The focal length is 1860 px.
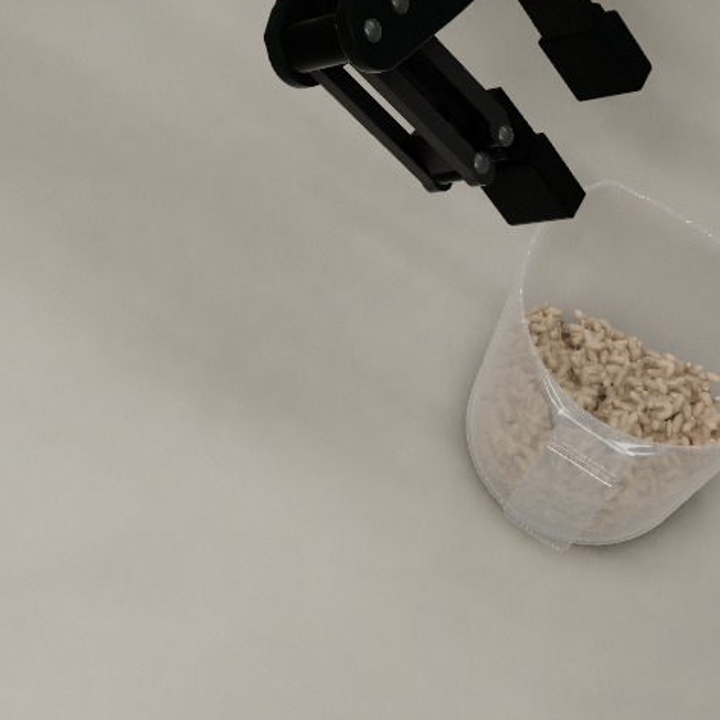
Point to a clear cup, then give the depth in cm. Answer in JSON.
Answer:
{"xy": [519, 441], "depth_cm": 45.0}

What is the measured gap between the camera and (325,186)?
0.517 meters

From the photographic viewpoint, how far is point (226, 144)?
51.8 cm

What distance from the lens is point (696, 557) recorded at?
0.488m

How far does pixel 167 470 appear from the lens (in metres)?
0.474

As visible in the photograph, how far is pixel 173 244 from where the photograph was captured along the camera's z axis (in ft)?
1.648

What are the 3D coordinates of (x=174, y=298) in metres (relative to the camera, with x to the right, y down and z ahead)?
(-0.049, -0.016, 0.495)

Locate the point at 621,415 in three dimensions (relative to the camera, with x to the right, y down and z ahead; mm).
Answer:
(65, 14, 468)

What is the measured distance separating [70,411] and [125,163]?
0.075 meters

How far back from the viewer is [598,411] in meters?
0.472

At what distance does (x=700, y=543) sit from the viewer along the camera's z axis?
1.606ft

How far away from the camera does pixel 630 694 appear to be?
0.468 meters
